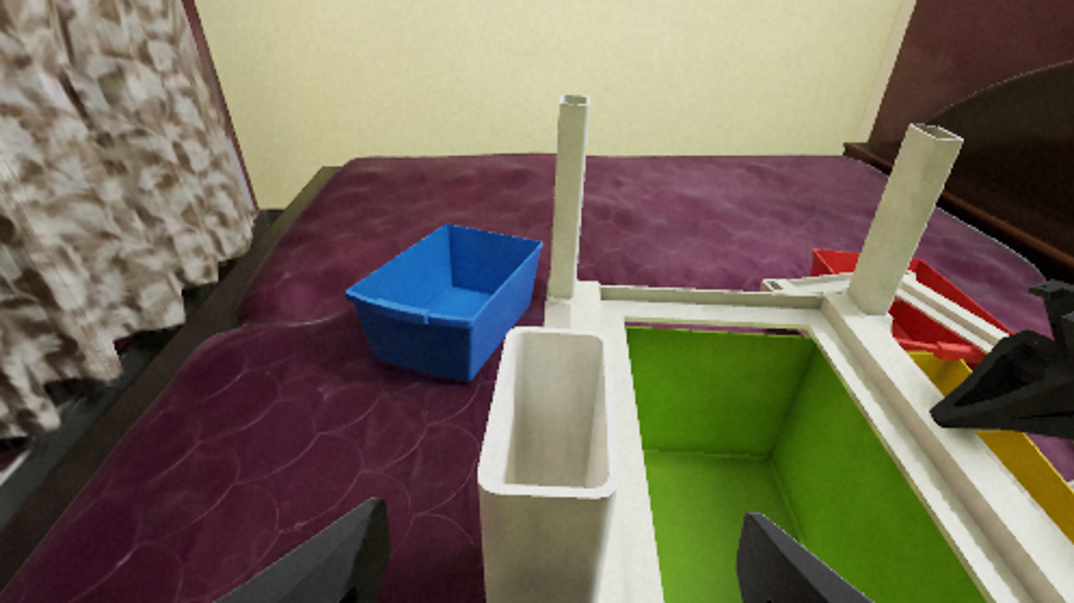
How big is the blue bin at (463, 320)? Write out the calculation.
Actual span ≈ 32.0 cm
Edge pixels: (358, 282), (522, 315)
Apparent span = √((522 - 358)² + (315 - 282)²) = 167 px
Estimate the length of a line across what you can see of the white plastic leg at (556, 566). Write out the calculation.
Actual span ≈ 1.9 cm
Edge pixels: (484, 566), (604, 566)
Apparent span = 604 - 484 = 120 px
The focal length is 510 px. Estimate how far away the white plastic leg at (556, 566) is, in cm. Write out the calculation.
Distance = focal length × actual span / apparent span = 510 × 1.9 / 120 = 8.1 cm
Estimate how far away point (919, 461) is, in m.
0.309
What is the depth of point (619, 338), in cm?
39.7
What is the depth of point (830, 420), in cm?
43.9
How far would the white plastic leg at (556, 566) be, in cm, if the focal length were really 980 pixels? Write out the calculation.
Distance = focal length × actual span / apparent span = 980 × 1.9 / 120 = 15.5 cm
